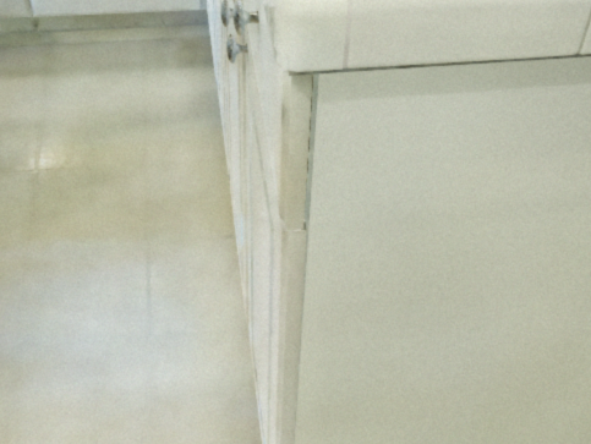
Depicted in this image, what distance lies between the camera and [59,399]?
136.8 cm

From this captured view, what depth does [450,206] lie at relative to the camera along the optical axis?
2.224ft

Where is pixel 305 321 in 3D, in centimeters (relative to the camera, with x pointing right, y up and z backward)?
(0.9, -9.0, -76.2)

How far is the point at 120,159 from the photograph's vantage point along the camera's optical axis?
1.783m

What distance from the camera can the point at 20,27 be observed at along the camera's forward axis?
2.087 metres

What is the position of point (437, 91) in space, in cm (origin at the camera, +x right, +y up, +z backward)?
(10.0, 9.2, -59.0)

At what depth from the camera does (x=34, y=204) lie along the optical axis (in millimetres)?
1680

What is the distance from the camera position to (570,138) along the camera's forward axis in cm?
64.2

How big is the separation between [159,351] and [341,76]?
0.965 metres

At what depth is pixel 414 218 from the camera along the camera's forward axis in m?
0.682

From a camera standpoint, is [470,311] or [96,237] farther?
[96,237]

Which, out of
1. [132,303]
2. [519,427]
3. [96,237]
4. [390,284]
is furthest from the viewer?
[96,237]

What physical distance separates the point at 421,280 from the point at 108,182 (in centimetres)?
111.5

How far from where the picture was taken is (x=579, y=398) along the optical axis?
3.066 feet

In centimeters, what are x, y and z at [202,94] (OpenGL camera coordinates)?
(-21.6, 29.5, -194.9)

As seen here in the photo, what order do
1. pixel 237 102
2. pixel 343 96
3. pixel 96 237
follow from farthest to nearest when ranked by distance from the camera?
pixel 96 237 > pixel 237 102 > pixel 343 96

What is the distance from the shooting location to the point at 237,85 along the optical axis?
3.608 feet

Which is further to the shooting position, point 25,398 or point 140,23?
point 140,23

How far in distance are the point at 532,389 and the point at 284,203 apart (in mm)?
412

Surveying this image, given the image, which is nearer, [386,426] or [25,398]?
[386,426]

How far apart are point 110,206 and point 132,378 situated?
0.420 m

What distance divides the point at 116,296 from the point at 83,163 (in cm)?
38.0

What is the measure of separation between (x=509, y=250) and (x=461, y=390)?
22.2 centimetres
